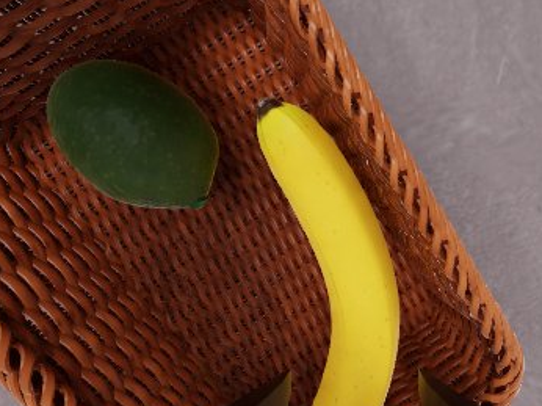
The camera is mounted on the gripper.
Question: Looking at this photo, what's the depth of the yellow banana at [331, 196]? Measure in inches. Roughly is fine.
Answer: Maybe 6 inches.

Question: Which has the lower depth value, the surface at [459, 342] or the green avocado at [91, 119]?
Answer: The green avocado at [91, 119].

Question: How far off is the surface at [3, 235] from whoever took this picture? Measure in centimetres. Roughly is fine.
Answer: It's roughly 19 centimetres from the lens.

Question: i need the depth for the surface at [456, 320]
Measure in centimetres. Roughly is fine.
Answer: It's 16 centimetres away.

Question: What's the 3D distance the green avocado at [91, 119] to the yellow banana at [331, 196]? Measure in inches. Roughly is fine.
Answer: Close to 4 inches.

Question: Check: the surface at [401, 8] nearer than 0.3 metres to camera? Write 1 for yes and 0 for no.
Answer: 1

